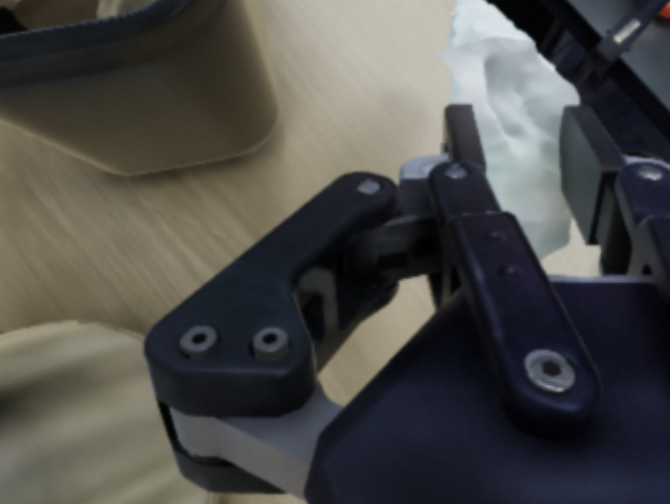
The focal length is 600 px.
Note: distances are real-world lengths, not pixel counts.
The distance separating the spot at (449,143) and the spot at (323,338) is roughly 2 inches.
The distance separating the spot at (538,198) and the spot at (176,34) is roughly 5 inches.
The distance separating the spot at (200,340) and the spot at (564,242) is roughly 5 inches.
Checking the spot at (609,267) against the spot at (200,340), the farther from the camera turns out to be the spot at (609,267).
